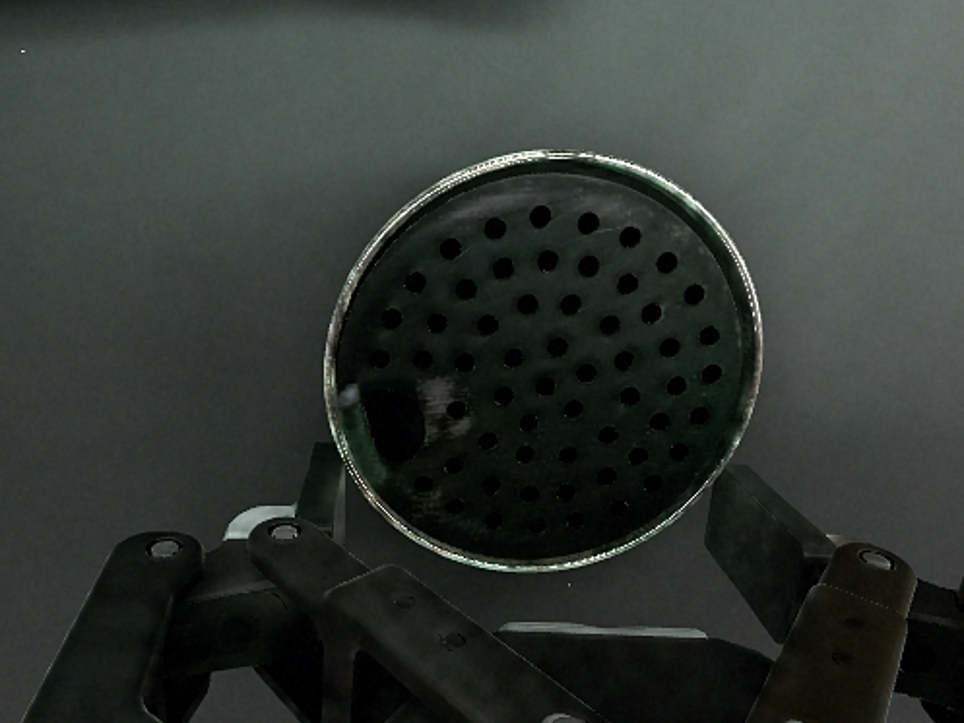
Q1. Guess how far the round perforated disc is from the lens.
A1. 14.9 centimetres

Q2. Where along the depth axis is the shallow round dish located at column 429, row 200, counting from the camera?
A2. 12.6 centimetres

Q3. Tell me how wide the round perforated disc is.
A3. 8.3 centimetres

